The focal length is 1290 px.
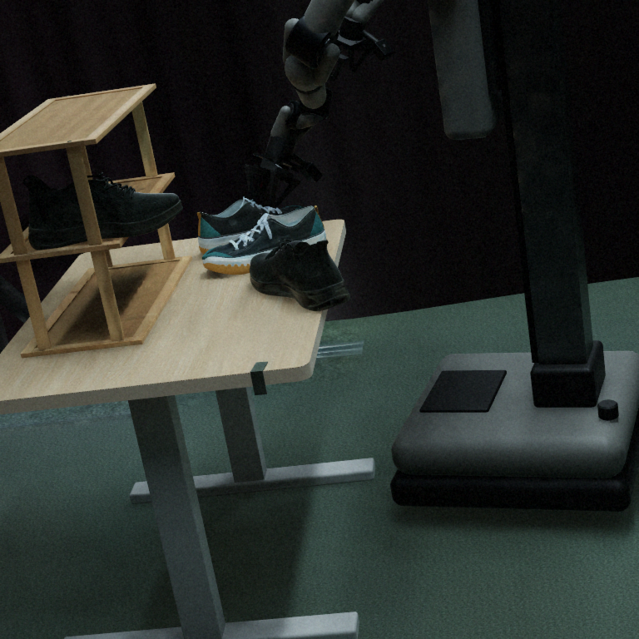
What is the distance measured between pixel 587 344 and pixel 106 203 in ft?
3.398

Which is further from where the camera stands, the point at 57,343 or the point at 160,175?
the point at 160,175

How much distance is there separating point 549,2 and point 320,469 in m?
1.162

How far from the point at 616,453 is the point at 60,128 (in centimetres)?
121.1

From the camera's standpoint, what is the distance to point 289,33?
7.766ft

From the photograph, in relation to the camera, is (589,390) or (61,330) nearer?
(61,330)

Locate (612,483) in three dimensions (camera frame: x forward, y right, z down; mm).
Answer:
(2510, 570, 319)

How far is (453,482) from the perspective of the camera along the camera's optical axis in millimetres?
2623

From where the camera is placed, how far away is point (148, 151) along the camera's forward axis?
262.8cm

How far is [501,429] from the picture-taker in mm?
2606

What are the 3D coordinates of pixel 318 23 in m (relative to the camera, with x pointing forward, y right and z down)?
(2.344, -0.002, -0.537)

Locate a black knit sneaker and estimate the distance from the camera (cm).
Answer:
[297, 268], 231.3 cm

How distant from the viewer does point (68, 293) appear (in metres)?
2.610

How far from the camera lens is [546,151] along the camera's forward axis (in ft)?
8.152

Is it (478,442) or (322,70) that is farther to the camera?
(478,442)

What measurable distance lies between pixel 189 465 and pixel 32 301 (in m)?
0.403

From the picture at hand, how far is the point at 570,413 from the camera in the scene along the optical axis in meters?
2.622

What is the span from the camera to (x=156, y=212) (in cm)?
224.0
